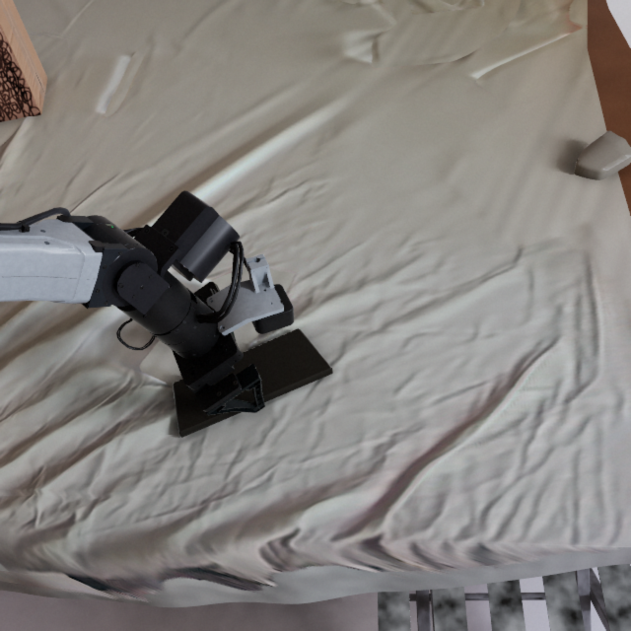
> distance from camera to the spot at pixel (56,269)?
612 millimeters
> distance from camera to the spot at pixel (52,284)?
617 millimeters
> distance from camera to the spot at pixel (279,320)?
798 millimeters
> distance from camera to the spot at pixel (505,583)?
930 millimeters
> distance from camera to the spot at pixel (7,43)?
1197 millimeters
